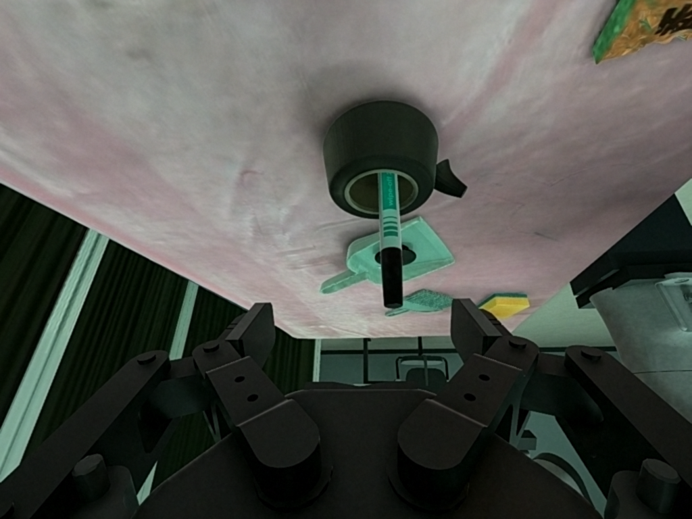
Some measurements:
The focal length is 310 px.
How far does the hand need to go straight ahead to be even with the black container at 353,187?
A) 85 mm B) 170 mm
B
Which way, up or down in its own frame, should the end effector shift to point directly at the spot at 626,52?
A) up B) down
A
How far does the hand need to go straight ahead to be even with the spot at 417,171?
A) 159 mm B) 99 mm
B
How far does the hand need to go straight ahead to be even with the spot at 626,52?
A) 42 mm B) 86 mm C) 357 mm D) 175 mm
B
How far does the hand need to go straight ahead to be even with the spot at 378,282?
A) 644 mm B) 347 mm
B
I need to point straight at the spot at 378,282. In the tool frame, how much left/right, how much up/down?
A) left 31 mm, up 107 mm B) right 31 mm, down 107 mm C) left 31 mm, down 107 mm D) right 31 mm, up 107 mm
B
